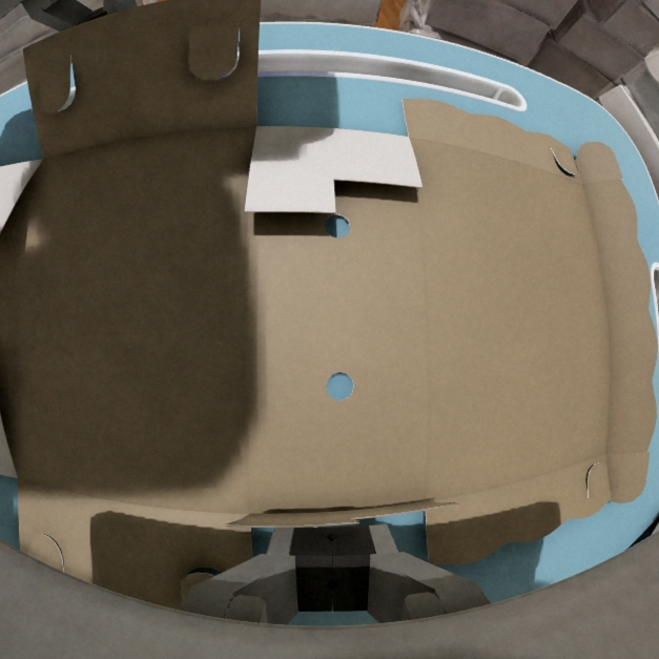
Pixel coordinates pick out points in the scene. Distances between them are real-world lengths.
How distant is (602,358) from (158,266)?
0.700ft

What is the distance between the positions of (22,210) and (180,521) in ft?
0.52

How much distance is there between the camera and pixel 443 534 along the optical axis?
0.11 metres

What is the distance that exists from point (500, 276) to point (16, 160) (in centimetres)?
25.7

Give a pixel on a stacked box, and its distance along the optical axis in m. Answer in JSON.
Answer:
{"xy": [488, 21], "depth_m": 0.216}

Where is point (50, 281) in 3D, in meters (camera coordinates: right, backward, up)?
(-0.117, -0.104, 0.021)

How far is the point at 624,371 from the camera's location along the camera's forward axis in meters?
0.13

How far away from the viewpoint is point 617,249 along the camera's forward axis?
13.2 cm

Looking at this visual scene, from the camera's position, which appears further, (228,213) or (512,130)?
(512,130)

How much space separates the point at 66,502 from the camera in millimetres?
94

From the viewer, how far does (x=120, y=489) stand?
0.330 ft

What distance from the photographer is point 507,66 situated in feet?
0.49

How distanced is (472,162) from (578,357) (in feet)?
0.35

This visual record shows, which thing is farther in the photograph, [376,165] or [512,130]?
[512,130]

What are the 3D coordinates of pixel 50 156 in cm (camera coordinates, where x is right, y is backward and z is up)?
(-13.9, -10.8, 8.7)

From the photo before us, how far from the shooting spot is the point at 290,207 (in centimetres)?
10.7

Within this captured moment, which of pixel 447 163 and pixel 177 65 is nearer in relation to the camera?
pixel 177 65

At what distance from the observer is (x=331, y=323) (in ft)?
0.38
